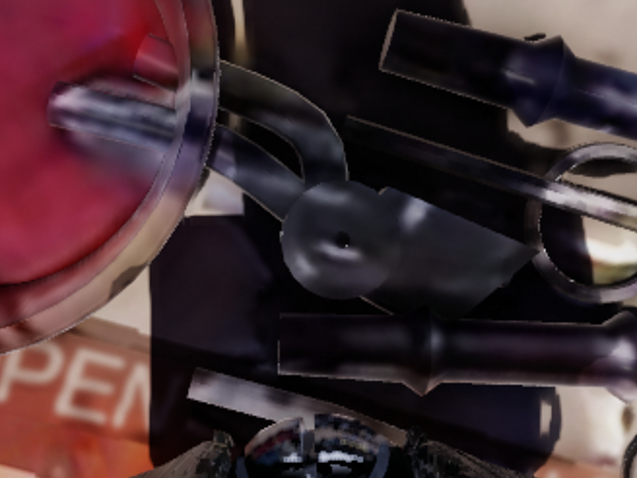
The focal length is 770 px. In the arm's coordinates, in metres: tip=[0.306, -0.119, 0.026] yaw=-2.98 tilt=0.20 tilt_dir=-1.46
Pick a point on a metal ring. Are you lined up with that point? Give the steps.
Metal ring: at (626, 154)
Spot straight below the gripper: (311, 418)
Error right in the picture ≈ 0.079 m
Error up in the picture ≈ 0.066 m
Picture right, in the arm's axes = (cos(yaw), sin(yaw)) = (cos(-2.98), sin(-2.98)) = (-0.987, -0.161)
Picture up, in the arm's axes = (-sin(yaw), cos(yaw)) = (0.161, -0.987)
Move = error right * picture right + error up * picture up = 0.079 * (-0.987, -0.161) + 0.066 * (0.161, -0.987) = (-0.067, -0.078) m
Target = tip + move = (0.306, -0.119) + (-0.067, -0.078) = (0.239, -0.197) m
Distance to move = sqrt((-0.067)^2 + (-0.078)^2) = 0.103 m
Lined up (within 0.02 m)? 0.103 >= 0.02, so no
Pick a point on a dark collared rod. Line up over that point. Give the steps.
Dark collared rod: at (420, 344)
Spot straight below the gripper: (311, 418)
Error right in the picture ≈ 0.025 m
Error up in the picture ≈ 0.021 m
Picture right, in the arm's axes = (cos(yaw), sin(yaw)) = (cos(-2.98), sin(-2.98)) = (-0.987, -0.161)
Picture up, in the arm's axes = (-sin(yaw), cos(yaw)) = (0.161, -0.987)
Move = error right * picture right + error up * picture up = 0.025 * (-0.987, -0.161) + 0.021 * (0.161, -0.987) = (-0.021, -0.025) m
Target = tip + move = (0.306, -0.119) + (-0.021, -0.025) = (0.285, -0.144) m
Distance to move = sqrt((-0.021)^2 + (-0.025)^2) = 0.033 m
Lined up to begin with (within 0.02 m)? 0.033 >= 0.02, so no
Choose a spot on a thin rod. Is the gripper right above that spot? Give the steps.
Thin rod: at (503, 173)
Spot straight below the gripper: (311, 418)
Error right in the picture ≈ 0.046 m
Error up in the picture ≈ 0.061 m
Picture right, in the arm's axes = (cos(yaw), sin(yaw)) = (cos(-2.98), sin(-2.98)) = (-0.987, -0.161)
Picture up, in the arm's axes = (-sin(yaw), cos(yaw)) = (0.161, -0.987)
Move = error right * picture right + error up * picture up = 0.046 * (-0.987, -0.161) + 0.061 * (0.161, -0.987) = (-0.036, -0.068) m
Target = tip + move = (0.306, -0.119) + (-0.036, -0.068) = (0.270, -0.187) m
Distance to move = sqrt((-0.036)^2 + (-0.068)^2) = 0.077 m
Lined up (within 0.02 m)? 0.077 >= 0.02, so no
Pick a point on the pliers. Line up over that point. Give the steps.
Pliers: at (346, 261)
Spot straight below the gripper: (311, 418)
Error right in the picture ≈ 0.008 m
Error up in the picture ≈ 0.040 m
Picture right, in the arm's axes = (cos(yaw), sin(yaw)) = (cos(-2.98), sin(-2.98)) = (-0.987, -0.161)
Picture up, in the arm's axes = (-sin(yaw), cos(yaw)) = (0.161, -0.987)
Move = error right * picture right + error up * picture up = 0.008 * (-0.987, -0.161) + 0.040 * (0.161, -0.987) = (-0.001, -0.041) m
Target = tip + move = (0.306, -0.119) + (-0.001, -0.041) = (0.305, -0.160) m
Distance to move = sqrt((-0.001)^2 + (-0.041)^2) = 0.041 m
Lined up to begin with (within 0.02 m)? 0.041 >= 0.02, so no
